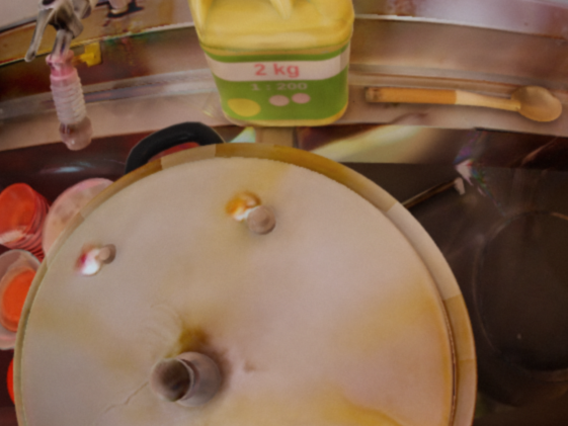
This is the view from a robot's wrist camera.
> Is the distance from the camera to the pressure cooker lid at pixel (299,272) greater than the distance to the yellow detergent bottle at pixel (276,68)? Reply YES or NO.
NO
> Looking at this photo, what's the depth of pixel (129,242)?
10.1 inches
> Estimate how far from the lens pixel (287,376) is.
8.5 inches
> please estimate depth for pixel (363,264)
9.4 inches
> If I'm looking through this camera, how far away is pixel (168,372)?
7.0 inches
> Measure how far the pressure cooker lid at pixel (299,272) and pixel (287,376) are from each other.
2.2 inches
